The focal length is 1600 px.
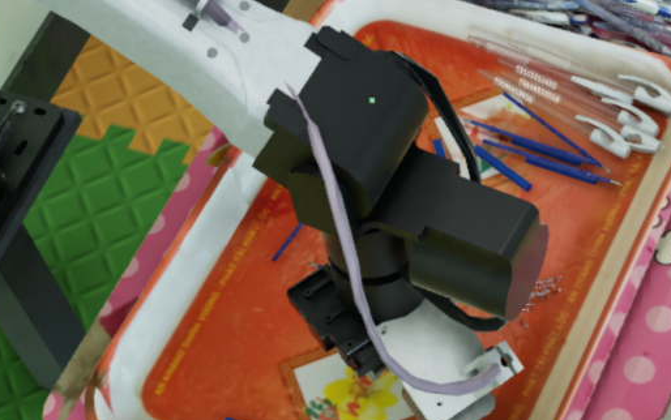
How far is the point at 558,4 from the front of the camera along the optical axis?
1.22 m

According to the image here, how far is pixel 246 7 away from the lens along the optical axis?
81.3 centimetres

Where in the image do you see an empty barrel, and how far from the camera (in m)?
[582, 110], 1.178 m

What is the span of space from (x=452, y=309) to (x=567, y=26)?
16.36 inches

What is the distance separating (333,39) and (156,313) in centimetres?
36.8

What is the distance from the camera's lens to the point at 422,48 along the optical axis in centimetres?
124.3

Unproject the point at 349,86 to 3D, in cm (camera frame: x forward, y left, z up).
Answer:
(81.3, -0.7, 6.2)

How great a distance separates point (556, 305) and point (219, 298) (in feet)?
0.78

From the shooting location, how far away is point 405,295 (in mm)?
930

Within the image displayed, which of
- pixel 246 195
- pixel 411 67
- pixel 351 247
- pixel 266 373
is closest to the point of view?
pixel 351 247

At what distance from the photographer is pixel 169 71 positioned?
2.695 ft

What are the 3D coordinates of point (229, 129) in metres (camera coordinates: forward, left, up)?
(0.828, 0.054, 0.041)

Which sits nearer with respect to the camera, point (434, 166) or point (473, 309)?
point (434, 166)

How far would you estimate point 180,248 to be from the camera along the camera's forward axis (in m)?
1.14

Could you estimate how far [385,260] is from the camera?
88.9 cm

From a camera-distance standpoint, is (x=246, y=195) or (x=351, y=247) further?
(x=246, y=195)

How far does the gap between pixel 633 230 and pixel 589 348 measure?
107mm

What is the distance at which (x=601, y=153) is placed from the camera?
45.82 inches
